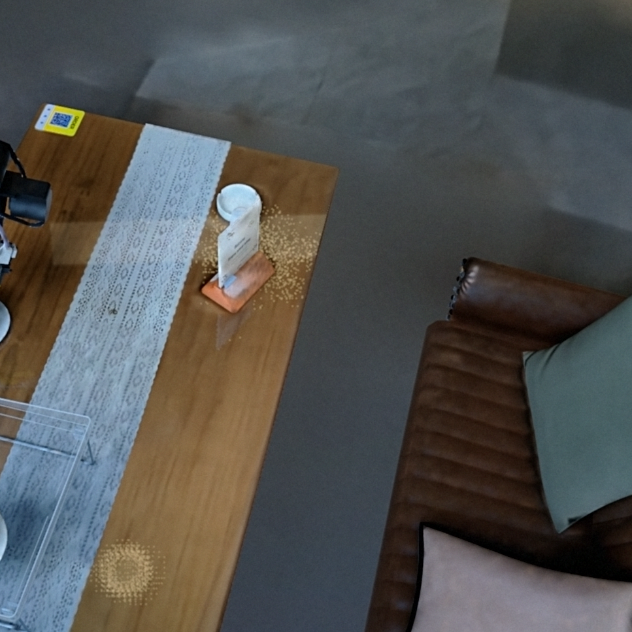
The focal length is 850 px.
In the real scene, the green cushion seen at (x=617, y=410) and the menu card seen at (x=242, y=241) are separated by 0.81 m, point to point.
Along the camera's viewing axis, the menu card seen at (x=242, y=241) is 1.60 m out.
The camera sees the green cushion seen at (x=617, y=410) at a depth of 1.71 m.
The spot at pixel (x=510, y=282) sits 2.02 m from the camera.
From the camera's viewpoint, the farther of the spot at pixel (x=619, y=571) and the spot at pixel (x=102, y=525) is the spot at pixel (x=619, y=571).
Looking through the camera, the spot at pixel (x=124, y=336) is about 1.61 m away.
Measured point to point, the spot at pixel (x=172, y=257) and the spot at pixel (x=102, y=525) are 0.56 m apart.
